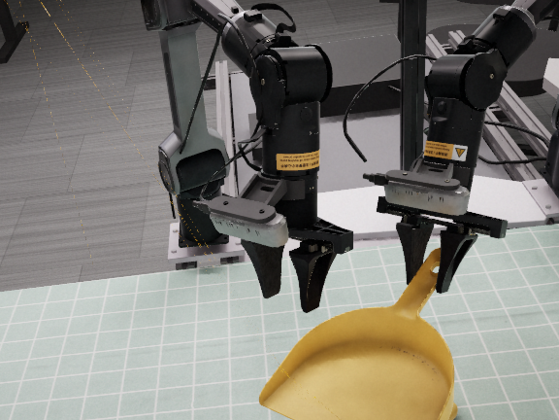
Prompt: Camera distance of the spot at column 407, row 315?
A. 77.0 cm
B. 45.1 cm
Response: A

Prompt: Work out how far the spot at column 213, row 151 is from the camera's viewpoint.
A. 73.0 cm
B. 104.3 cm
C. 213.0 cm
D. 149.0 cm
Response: B

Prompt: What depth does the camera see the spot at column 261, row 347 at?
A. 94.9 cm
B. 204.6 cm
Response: A

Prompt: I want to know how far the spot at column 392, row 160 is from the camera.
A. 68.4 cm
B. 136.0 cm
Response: B

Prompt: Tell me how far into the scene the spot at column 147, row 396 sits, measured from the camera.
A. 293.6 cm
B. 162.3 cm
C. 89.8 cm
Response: C

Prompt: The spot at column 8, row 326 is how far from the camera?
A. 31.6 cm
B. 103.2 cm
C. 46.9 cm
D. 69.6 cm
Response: B

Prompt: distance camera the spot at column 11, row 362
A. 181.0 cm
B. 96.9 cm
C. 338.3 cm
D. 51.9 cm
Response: B

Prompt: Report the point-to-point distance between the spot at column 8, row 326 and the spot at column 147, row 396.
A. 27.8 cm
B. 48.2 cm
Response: A

